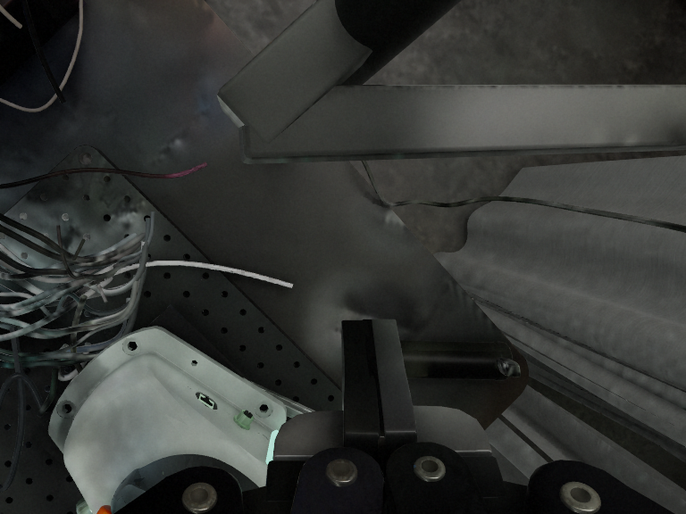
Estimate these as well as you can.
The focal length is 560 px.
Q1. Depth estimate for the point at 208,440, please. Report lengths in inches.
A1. 17.2in

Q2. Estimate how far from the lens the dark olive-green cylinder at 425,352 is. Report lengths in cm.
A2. 56.0cm

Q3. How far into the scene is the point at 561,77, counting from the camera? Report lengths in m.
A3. 1.591m

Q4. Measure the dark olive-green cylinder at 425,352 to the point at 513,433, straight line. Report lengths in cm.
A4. 41.8cm

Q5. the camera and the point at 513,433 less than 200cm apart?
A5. yes

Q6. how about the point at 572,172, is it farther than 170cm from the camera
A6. no

